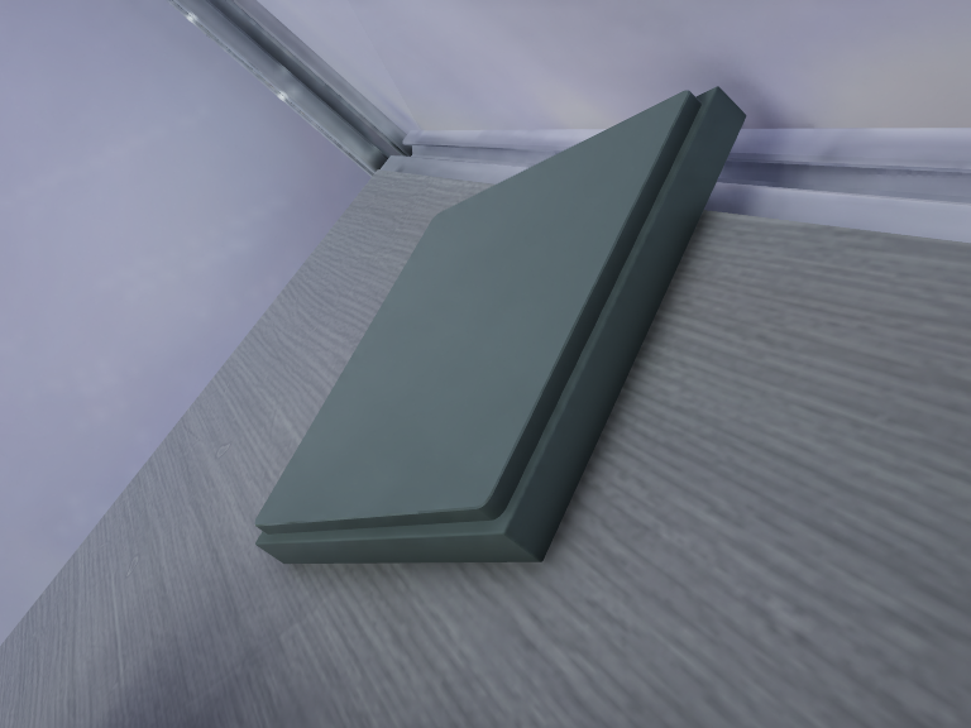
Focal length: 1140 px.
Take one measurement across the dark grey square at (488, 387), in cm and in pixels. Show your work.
Real span ≈ 13.4 cm
Edges: (385, 563), (655, 105)
Span in the image = √((655 - 385)² + (563 - 105)²) = 532 px
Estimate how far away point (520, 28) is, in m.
0.364
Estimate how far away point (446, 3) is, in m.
0.392
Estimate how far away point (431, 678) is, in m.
0.239
